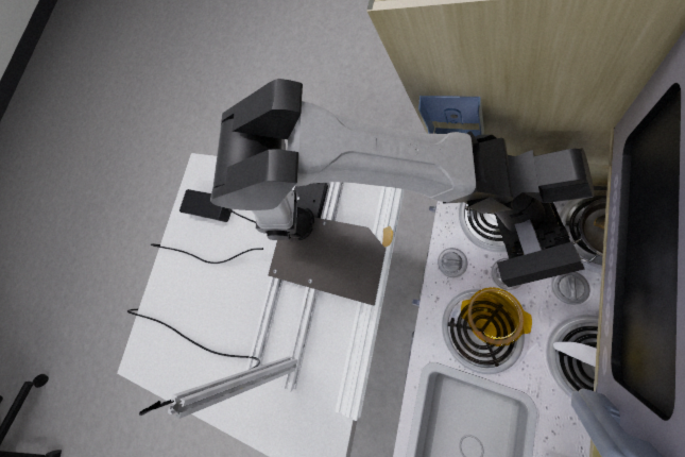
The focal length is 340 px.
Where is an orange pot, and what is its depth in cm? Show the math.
Position in the image: (483, 308)
Opposite edges: (474, 333), (518, 300)
Apparent size = sqrt((518 - 474)**2 + (333 - 300)**2) = 55 px
Physical size ~ 8.7 cm
Depth = focal length * physical size / apparent size = 340 * 8.7 / 55 = 53.8 cm
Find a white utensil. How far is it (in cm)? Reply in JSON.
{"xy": [570, 348], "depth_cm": 52.3}
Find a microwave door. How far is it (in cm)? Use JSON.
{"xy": [638, 433], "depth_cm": 23.2}
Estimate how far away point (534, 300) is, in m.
0.58
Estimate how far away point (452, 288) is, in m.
0.63
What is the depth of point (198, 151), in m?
1.83
